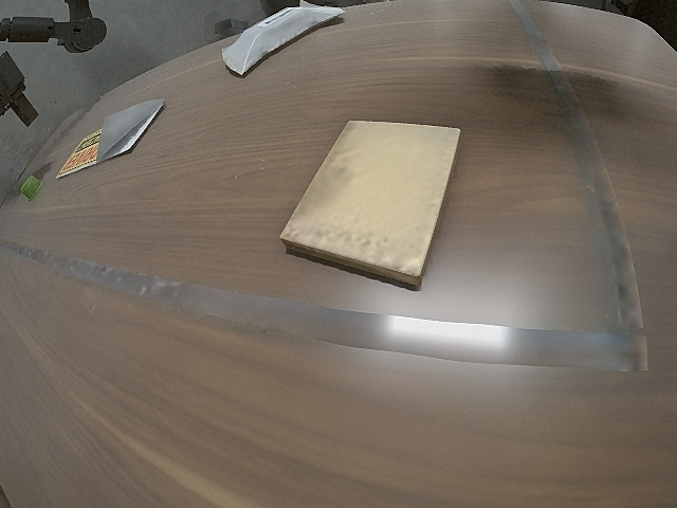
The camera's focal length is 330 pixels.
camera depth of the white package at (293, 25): 34 cm
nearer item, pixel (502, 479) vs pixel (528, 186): Pixel (502, 479)
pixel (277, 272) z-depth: 17 cm
